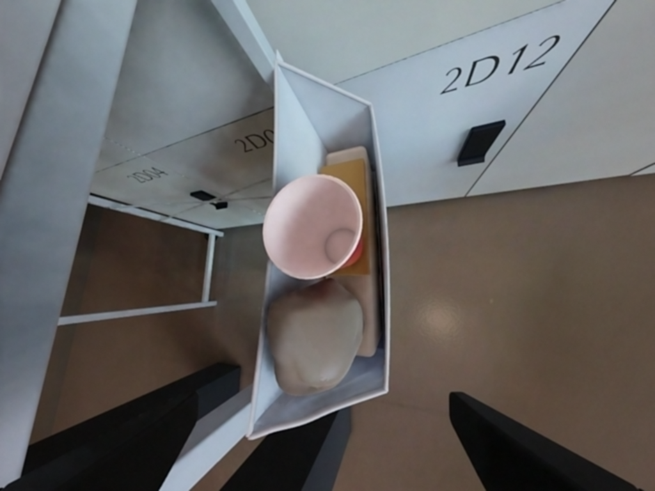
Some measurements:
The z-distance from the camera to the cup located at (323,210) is 23.1 centimetres.
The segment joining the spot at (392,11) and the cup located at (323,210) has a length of 22.3 centimetres.
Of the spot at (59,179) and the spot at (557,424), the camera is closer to the spot at (59,179).
